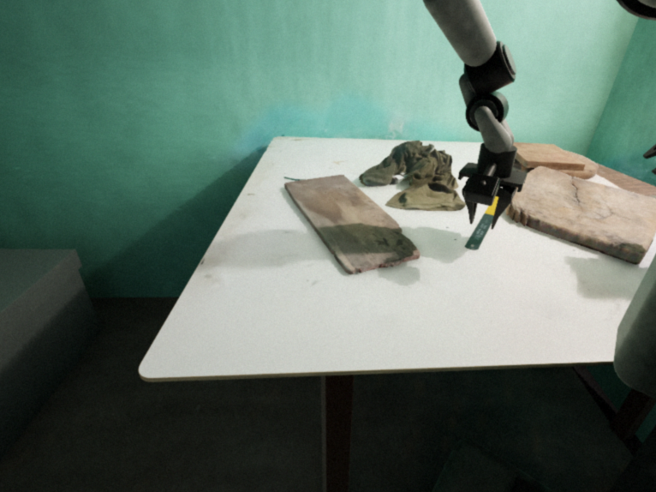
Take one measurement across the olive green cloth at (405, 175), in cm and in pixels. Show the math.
Physical size ≈ 21.9 cm
Opposite edges: (360, 175), (452, 175)
Size in pixels = 452 - 360 = 92 px
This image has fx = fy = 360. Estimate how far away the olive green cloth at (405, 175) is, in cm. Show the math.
Distance from the camera = focal length · physical size / size in pixels = 360 · 21.9 / 92 = 85.7 cm
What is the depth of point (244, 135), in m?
1.20
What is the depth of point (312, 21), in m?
1.06
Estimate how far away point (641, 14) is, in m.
0.28
